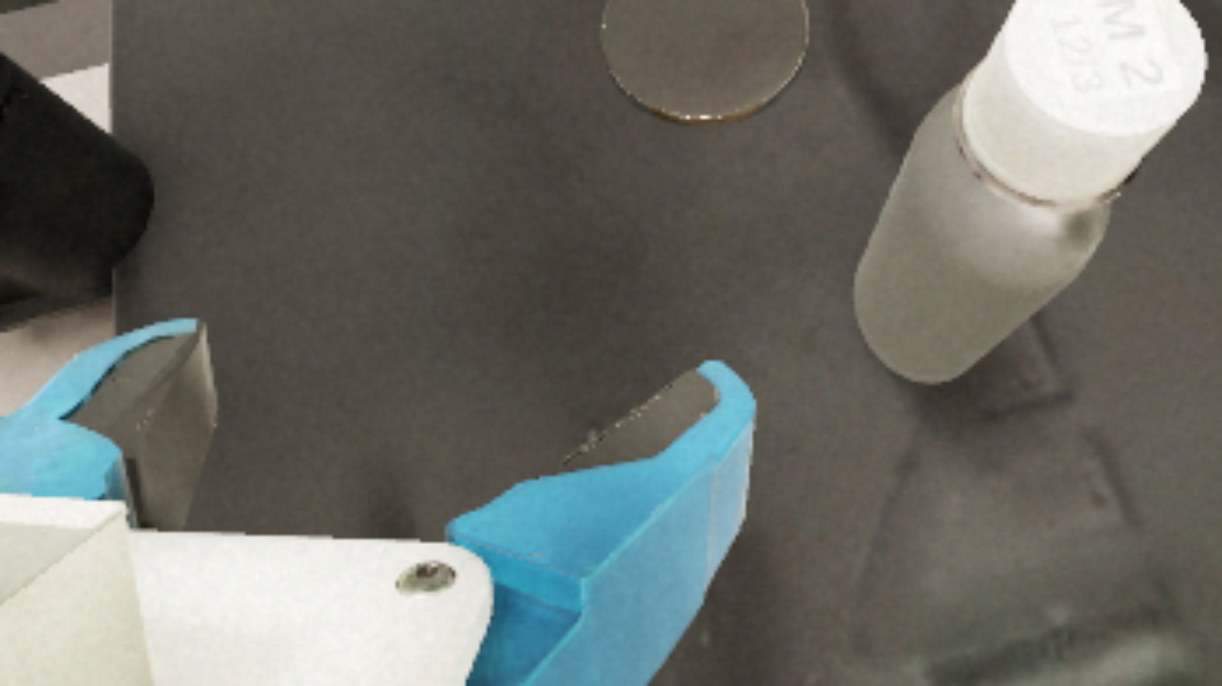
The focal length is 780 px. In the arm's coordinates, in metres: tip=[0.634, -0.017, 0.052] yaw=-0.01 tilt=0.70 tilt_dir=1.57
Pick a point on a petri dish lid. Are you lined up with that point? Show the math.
Petri dish lid: at (684, 33)
Where the gripper would land if lowered straight down: (558, 441)
Gap right in the image ≈ 0.037 m
Gap up in the image ≈ 0.182 m
Image right, in the arm's axes = (cos(yaw), sin(yaw)) = (cos(-0.01), sin(-0.01)) = (1.000, -0.010)
Image up, in the arm's axes = (-sin(yaw), cos(yaw)) = (0.010, 1.000)
Move = gap right × image right + gap up × image up = 0.037 × (1.000, -0.010) + 0.182 × (0.010, 1.000) = (0.039, 0.182) m
Goal = tip + move = (0.634, -0.017) + (0.039, 0.182) = (0.673, 0.165) m
Length of the move = √(0.039² + 0.182²) = 0.186 m
Lined up (within 0.02 m)? 0.186 ≥ 0.02, so no
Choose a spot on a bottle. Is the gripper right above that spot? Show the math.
Bottle: at (961, 253)
Where the gripper would land if lowered straight down: (558, 441)
Gap right in the image ≈ 0.123 m
Gap up in the image ≈ 0.038 m
Image right, in the arm's axes = (cos(yaw), sin(yaw)) = (cos(-0.01), sin(-0.01)) = (1.000, -0.010)
Image up, in the arm's axes = (-sin(yaw), cos(yaw)) = (0.010, 1.000)
Move = gap right × image right + gap up × image up = 0.123 × (1.000, -0.010) + 0.038 × (0.010, 1.000) = (0.123, 0.037) m
Goal = tip + move = (0.634, -0.017) + (0.123, 0.037) = (0.757, 0.020) m
Length of the move = √(0.123² + 0.037²) = 0.128 m
Lined up (within 0.02 m)? 0.128 ≥ 0.02, so no
